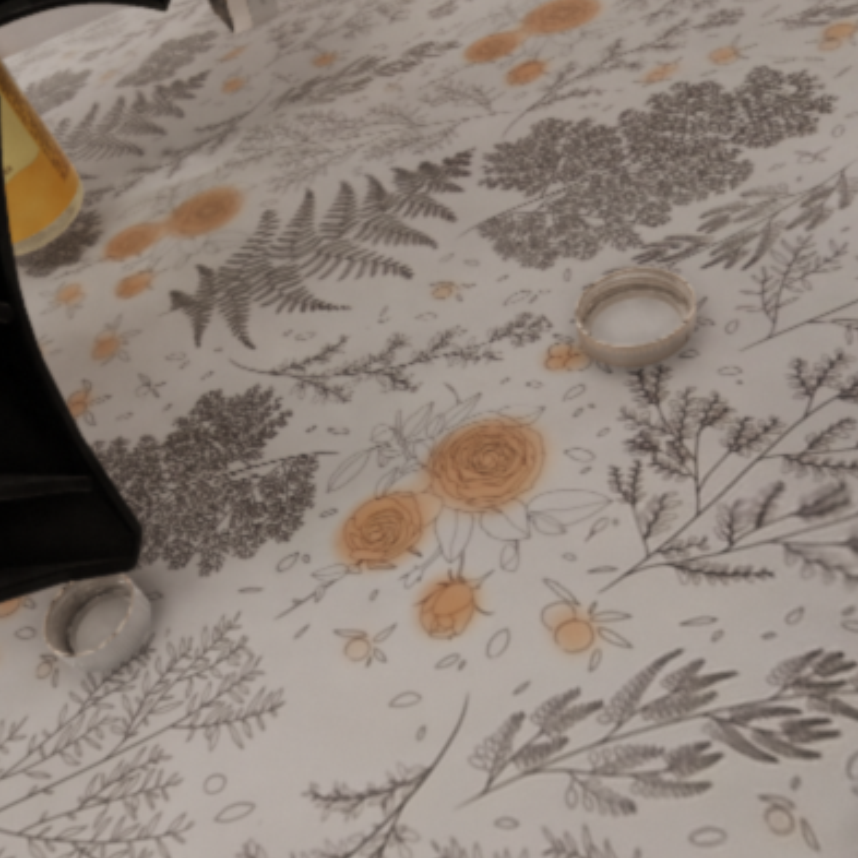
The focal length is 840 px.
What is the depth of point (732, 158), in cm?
34.1
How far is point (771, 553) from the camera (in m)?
0.236
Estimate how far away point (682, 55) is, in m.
0.394
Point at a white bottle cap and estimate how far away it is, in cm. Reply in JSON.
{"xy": [108, 605], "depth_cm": 29.1}
